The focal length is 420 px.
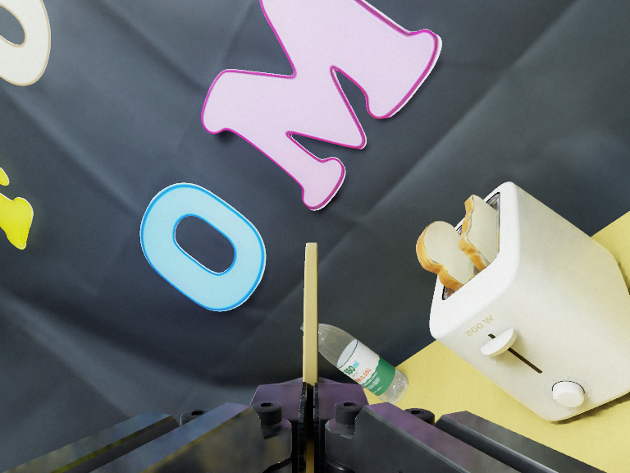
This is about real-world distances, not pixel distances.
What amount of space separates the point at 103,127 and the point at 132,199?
160 mm

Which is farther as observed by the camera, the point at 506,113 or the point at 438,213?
the point at 438,213

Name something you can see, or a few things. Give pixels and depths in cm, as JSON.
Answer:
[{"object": "white toaster", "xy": [539, 353], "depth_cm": 39.4}, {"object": "clear plastic bottle", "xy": [363, 372], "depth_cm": 76.2}]

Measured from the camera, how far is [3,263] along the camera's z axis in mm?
1259

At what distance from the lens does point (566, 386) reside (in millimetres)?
395

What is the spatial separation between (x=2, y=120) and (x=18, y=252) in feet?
1.297

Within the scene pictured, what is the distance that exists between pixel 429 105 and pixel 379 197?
7.22 inches

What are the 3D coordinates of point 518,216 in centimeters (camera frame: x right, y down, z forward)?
(21.6, -2.1, 44.7)

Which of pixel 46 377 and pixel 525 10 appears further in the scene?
pixel 46 377

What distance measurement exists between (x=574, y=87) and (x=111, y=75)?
0.816 metres

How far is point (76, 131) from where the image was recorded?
3.070ft

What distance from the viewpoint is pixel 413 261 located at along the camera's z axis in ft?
2.751

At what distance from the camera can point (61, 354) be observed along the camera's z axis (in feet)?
4.178

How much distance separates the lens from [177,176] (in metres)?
0.884

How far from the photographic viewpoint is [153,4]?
0.737 metres

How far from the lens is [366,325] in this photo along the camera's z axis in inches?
37.79

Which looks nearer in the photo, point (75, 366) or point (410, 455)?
point (410, 455)

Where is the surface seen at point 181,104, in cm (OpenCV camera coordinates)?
(-25.6, -25.2, 80.7)
